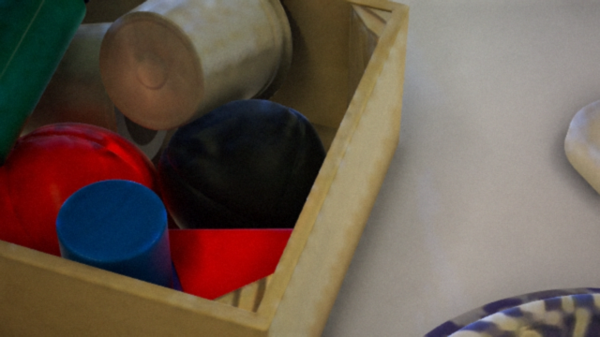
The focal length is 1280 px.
<question>For the point at (x=275, y=260) and the point at (x=336, y=74), whose distance to the camera is larger?
A) the point at (x=275, y=260)
B) the point at (x=336, y=74)</question>
<answer>B) the point at (x=336, y=74)</answer>
<question>How far into the scene is the point at (x=169, y=286), counting from the camera?
A) 35.1 cm
B) 3.5 cm
C) 7.5 cm
D) 16.3 cm</question>
<answer>A) 35.1 cm</answer>
<question>From this vantage point, how far off is the point at (x=479, y=329)?
A) 34.0 cm
B) 16.6 cm</question>
<answer>A) 34.0 cm</answer>
<question>What's the camera depth reading for the point at (x=241, y=220)?
A) 36.9 cm
B) 9.5 cm
C) 18.7 cm</question>
<answer>A) 36.9 cm</answer>
<question>How far does the point at (x=38, y=104) lie from the point of view of this shot?
A) 10.3 cm
B) 20.6 cm
C) 41.0 cm
D) 5.2 cm</question>
<answer>C) 41.0 cm</answer>
<question>distance from camera to the point at (x=38, y=88)?
A) 38.7 cm
B) 64.6 cm</question>
<answer>A) 38.7 cm</answer>
